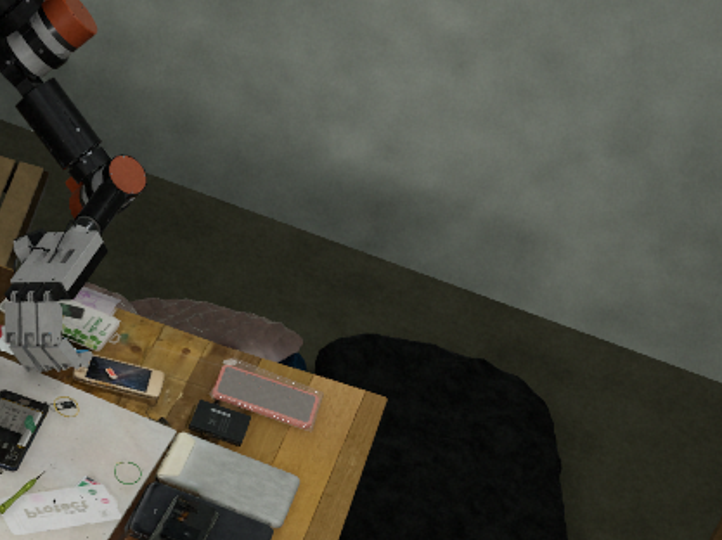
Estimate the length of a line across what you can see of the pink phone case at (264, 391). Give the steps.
Physical span ≈ 16.3 cm
Endpoints: (218, 375), (318, 411)
Span in the image = √((318 - 218)² + (411 - 375)²) = 106 px
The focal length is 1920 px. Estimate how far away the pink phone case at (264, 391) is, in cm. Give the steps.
Depth = focal length · physical span / span in the image = 1920 · 16.3 / 106 = 295.2 cm
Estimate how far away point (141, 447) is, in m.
2.768
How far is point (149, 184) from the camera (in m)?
4.813
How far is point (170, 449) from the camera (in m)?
2.788
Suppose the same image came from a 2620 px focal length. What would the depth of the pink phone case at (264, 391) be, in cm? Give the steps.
Depth = focal length · physical span / span in the image = 2620 · 16.3 / 106 = 402.9 cm
